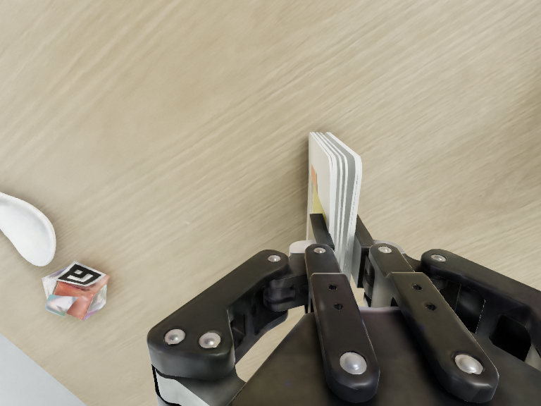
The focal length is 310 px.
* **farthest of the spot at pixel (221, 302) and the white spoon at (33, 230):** The white spoon at (33, 230)
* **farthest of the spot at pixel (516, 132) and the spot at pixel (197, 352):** The spot at pixel (516, 132)
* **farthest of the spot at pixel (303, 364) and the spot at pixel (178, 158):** The spot at pixel (178, 158)
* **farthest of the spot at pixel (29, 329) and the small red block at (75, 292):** The spot at pixel (29, 329)
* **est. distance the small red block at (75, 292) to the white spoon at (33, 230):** 2.5 inches
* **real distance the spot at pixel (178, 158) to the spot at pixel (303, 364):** 7.6 inches
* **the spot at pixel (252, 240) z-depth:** 10.2 inches
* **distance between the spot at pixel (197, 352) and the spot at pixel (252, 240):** 7.2 inches
